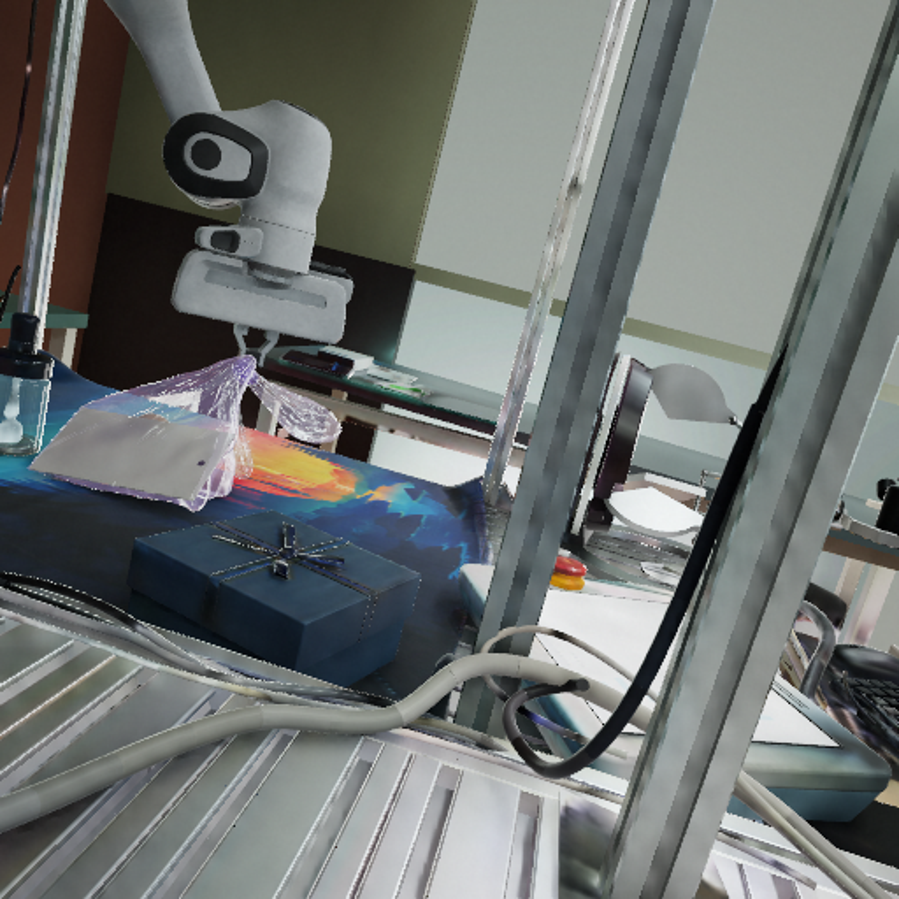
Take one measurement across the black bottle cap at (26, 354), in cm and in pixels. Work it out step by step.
Real size ≈ 7.1 cm
Endpoints: (26, 312), (26, 378)
Size in the image = 378 − 312 = 66 px
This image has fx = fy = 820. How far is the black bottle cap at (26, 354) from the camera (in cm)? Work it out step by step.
Depth = focal length × real size / size in the image = 820 × 7.1 / 66 = 88.2 cm
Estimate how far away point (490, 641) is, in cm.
43.5
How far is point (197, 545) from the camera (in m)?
0.58
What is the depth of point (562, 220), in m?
1.13
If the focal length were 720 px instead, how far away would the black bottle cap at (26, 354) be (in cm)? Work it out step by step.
Depth = focal length × real size / size in the image = 720 × 7.1 / 66 = 77.5 cm
